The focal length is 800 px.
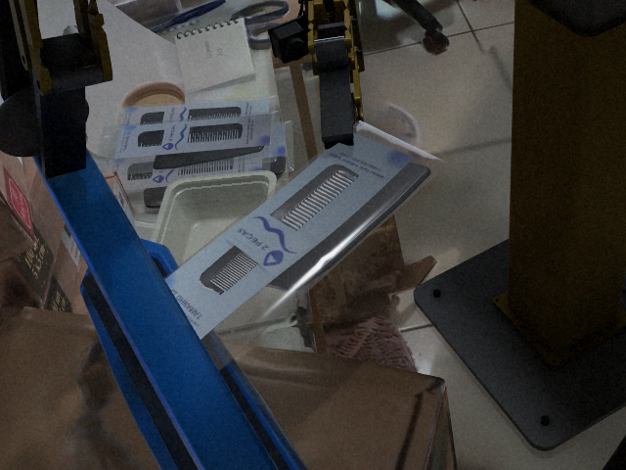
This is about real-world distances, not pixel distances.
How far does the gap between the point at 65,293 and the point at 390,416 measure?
36.2 cm

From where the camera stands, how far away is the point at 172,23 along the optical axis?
3.897 feet

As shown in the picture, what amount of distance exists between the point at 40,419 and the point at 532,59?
2.844ft

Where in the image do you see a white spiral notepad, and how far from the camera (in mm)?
(224, 61), 1080 mm

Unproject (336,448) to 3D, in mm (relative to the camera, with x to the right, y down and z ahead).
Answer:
(15, 134, 502)

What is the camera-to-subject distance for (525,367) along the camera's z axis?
1.539 m

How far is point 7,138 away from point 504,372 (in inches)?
50.39

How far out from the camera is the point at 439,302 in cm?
167.8

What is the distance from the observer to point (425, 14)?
2294 millimetres

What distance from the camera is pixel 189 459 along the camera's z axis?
0.418m

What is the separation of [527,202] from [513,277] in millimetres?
234

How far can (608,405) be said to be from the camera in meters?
1.458

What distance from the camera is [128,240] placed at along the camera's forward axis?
0.405 metres

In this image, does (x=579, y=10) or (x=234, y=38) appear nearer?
(x=579, y=10)

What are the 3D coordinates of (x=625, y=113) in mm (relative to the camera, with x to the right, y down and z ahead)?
(452, -176, 1159)

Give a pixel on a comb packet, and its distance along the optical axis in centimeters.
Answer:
(345, 195), 51.8 centimeters

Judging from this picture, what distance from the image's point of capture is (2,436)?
562mm

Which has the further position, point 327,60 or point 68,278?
point 68,278

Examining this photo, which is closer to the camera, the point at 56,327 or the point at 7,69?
the point at 7,69
